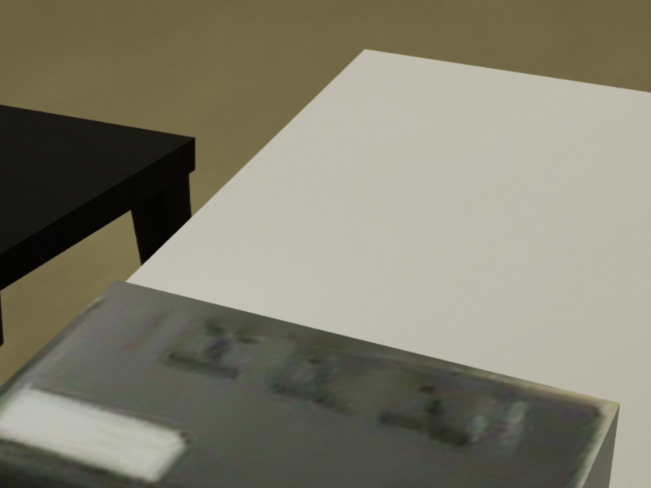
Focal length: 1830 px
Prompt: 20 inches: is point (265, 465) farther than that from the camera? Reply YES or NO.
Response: YES

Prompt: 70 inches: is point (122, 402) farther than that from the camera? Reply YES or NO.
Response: NO

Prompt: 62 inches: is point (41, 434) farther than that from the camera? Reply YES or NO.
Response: NO

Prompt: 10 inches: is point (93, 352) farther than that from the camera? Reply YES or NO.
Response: YES

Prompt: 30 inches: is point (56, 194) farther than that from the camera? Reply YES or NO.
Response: YES

